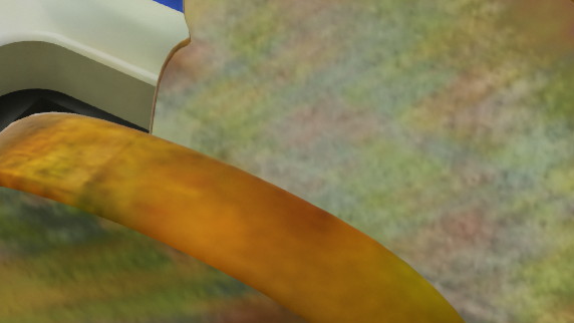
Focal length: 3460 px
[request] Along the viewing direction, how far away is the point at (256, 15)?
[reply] 19.8 inches
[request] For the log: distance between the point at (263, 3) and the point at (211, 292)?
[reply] 3.1 inches
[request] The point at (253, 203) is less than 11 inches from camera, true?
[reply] No
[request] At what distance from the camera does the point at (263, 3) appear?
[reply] 19.7 inches
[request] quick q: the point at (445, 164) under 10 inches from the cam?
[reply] No
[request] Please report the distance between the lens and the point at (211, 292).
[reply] 17.0 inches
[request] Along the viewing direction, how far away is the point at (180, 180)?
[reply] 17.3 inches
